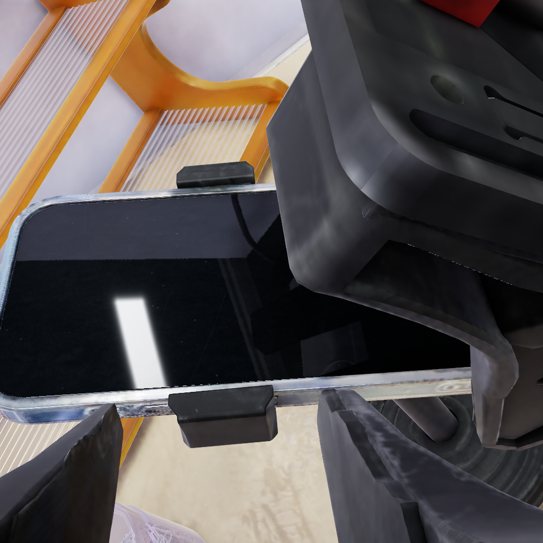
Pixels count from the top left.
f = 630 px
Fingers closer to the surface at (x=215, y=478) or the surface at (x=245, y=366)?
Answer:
the surface at (x=245, y=366)
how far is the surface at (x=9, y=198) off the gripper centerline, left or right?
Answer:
6.0 in to the left
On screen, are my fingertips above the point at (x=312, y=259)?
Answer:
no
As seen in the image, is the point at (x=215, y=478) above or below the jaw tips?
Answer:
below
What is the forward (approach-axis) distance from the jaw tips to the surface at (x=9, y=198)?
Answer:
10.1 in
